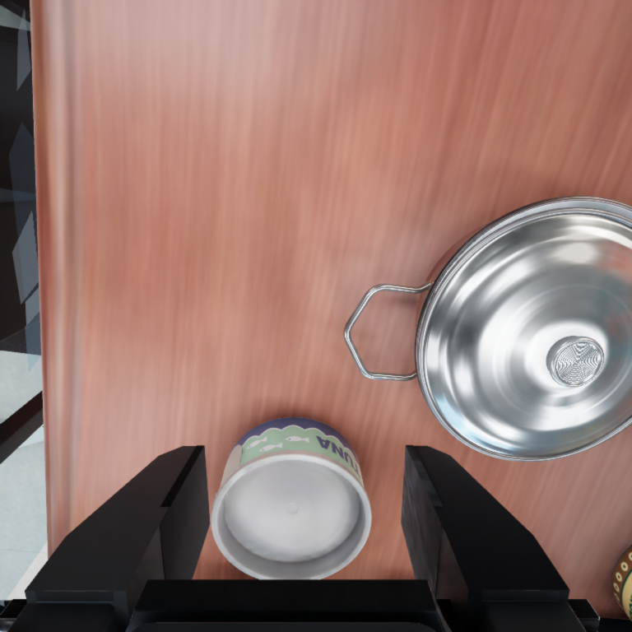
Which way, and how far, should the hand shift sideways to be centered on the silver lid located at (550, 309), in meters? 0.077 right
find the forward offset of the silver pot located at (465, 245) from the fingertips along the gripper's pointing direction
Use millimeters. 41
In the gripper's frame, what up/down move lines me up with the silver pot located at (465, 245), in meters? 0.059 up
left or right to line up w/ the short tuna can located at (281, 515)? left
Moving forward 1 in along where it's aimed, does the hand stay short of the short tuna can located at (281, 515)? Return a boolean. true
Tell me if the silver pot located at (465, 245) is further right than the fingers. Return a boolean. true
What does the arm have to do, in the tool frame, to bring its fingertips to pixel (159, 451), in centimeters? 7.0 left, 3.8 down, 7.6 forward
